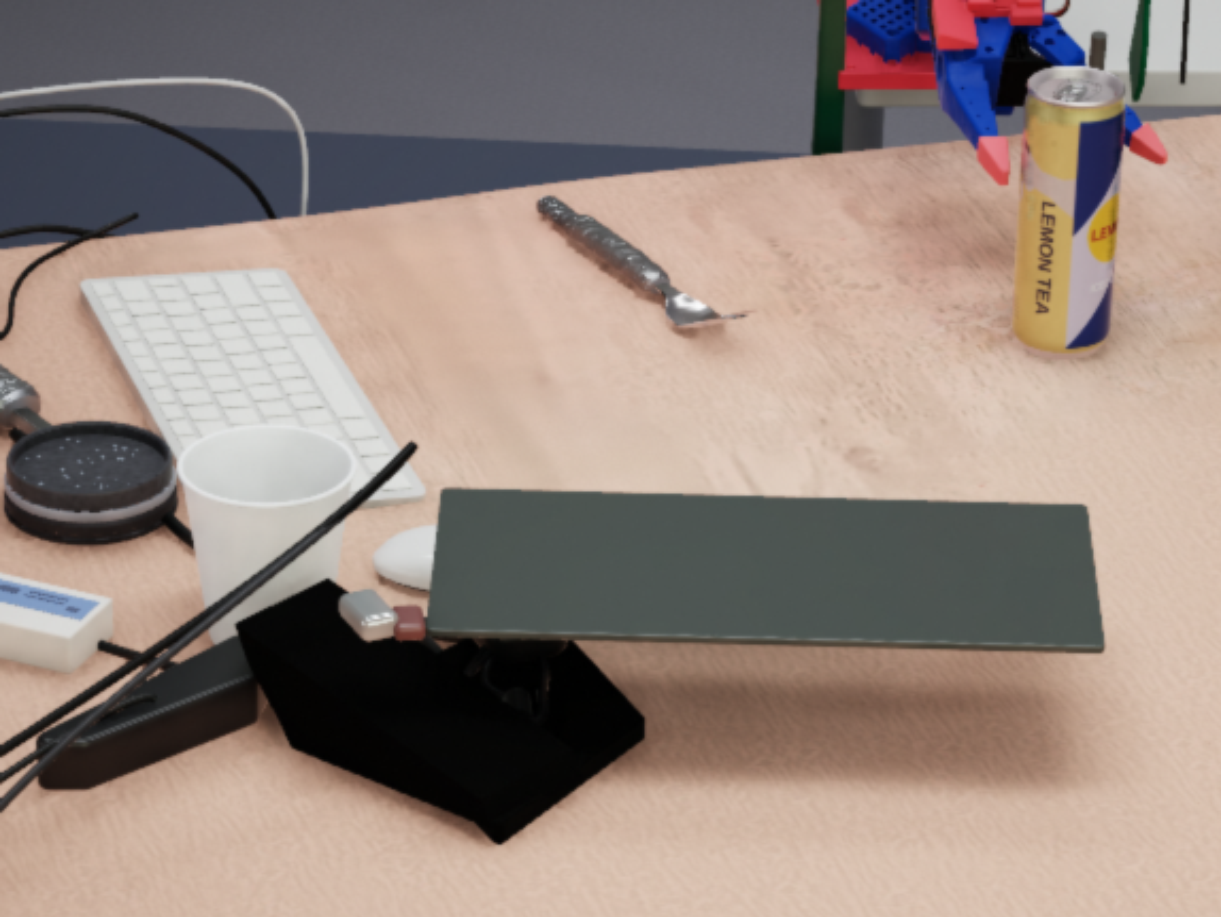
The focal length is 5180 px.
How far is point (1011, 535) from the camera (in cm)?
237.8
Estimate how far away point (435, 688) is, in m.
2.312
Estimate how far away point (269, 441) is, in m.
2.417
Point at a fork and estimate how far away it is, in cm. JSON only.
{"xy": [592, 232], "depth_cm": 280.0}
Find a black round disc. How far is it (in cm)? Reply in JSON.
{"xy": [41, 496], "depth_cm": 248.3}
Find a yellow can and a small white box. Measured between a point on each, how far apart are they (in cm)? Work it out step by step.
Yellow can: at (1085, 207), depth ≈ 266.6 cm
Small white box: at (30, 630), depth ≈ 237.6 cm
Difference across the image ≈ 54.4 cm
Depth difference = 266.6 - 237.6 = 29.0 cm
Distance = √(difference across the image² + depth difference²) = √(54.4² + 29.0²) = 61.6 cm
